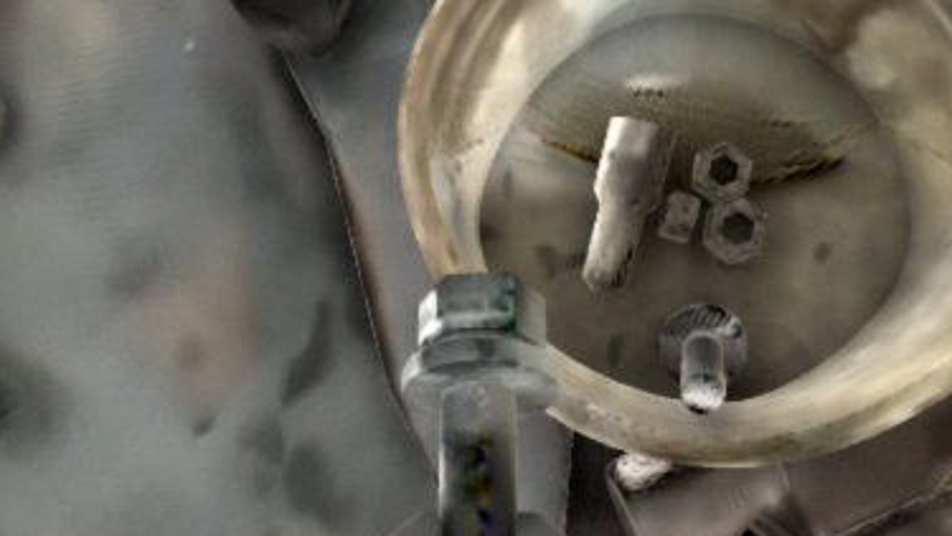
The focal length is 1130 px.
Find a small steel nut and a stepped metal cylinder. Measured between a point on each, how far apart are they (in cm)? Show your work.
Small steel nut: at (717, 217), depth ~ 23.2 cm
Stepped metal cylinder: at (638, 151), depth ~ 22.6 cm
Offset in the image plane ~ 2.1 cm
Depth offset = 23.2 - 22.6 = 0.6 cm
Total distance = sqrt(offset in the image plane**2 + depth offset**2) = sqrt(2.1**2 + 0.6**2) = 2.2 cm
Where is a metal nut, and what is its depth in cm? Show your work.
Position in the image: (709, 156)
Edge pixels: (697, 155), (746, 192)
Size in pixels = sqrt((746 - 697)**2 + (192 - 155)**2) = 61 px
True size ~ 1.3 cm
Distance from the camera = focal length * true size / size in pixels = 1130 * 1.3 / 61 = 24.1 cm
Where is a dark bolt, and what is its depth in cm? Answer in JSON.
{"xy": [476, 377], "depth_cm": 11.8}
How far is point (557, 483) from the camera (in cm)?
26.3
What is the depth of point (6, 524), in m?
0.27
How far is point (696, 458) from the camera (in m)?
0.19
